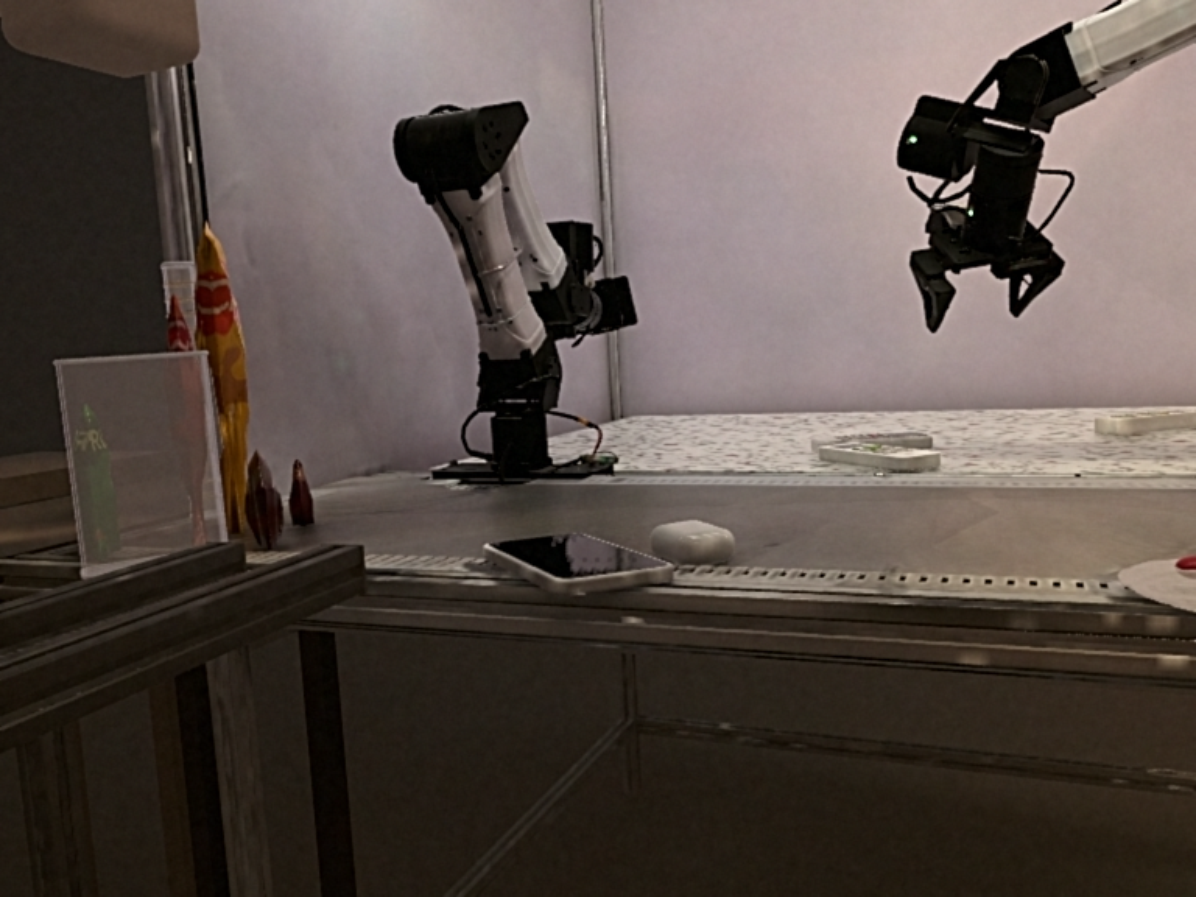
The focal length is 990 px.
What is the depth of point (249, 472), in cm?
80.7
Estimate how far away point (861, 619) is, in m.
0.504
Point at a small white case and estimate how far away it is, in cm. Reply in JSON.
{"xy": [712, 542], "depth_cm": 62.5}
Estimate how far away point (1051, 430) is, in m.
1.290
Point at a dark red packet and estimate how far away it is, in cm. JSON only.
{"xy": [257, 494], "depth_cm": 77.5}
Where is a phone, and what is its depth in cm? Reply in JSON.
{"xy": [598, 561], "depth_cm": 58.7}
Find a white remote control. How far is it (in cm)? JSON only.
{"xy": [835, 455], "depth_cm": 107.8}
